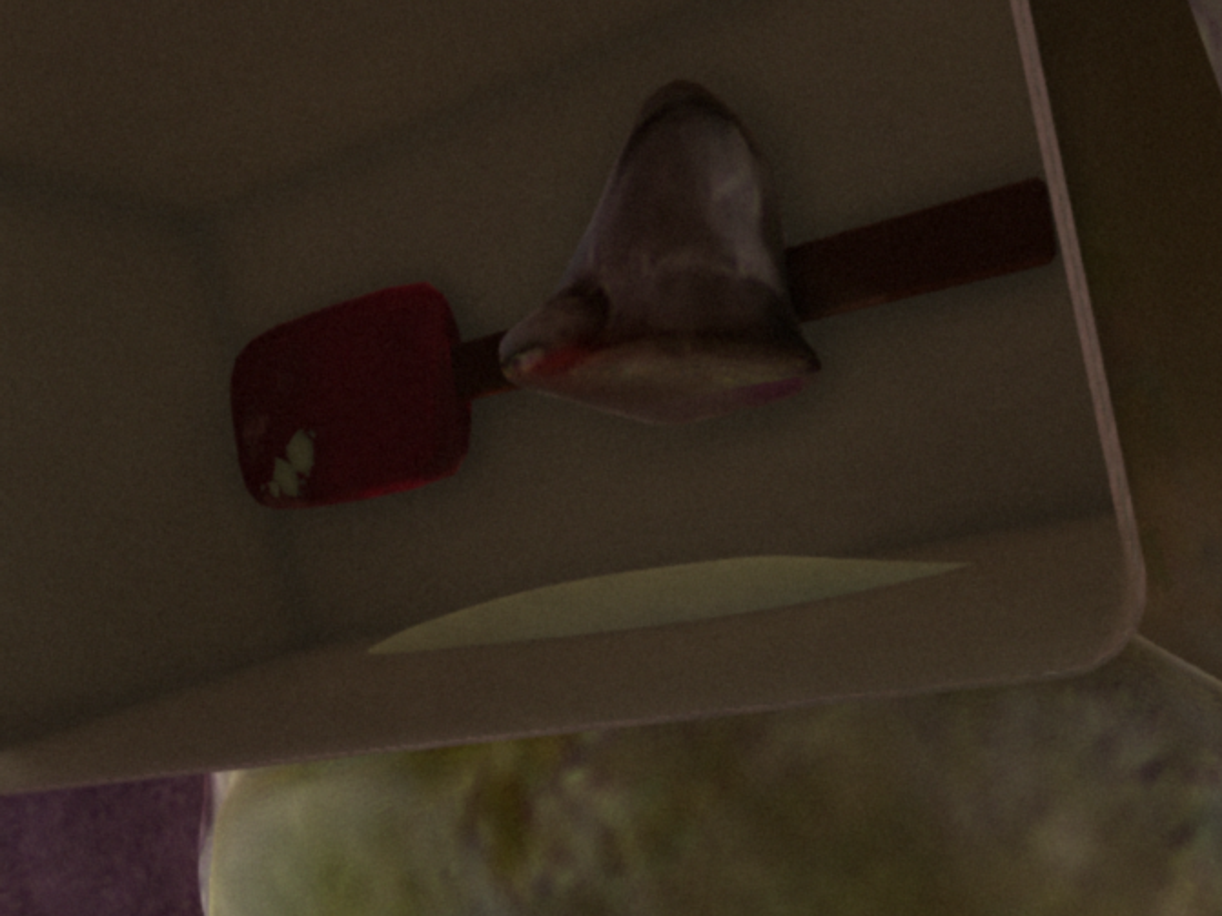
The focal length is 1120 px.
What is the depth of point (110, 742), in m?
0.26
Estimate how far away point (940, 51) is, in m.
0.27
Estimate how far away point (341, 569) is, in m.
0.37
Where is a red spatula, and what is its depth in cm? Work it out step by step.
Location: (321, 419)
Endpoints: (355, 297), (394, 493)
Apparent size = √((394 − 355)² + (493 − 297)²) = 200 px
True size ≈ 6.2 cm
Depth = focal length × true size / apparent size = 1120 × 6.2 / 200 = 34.7 cm
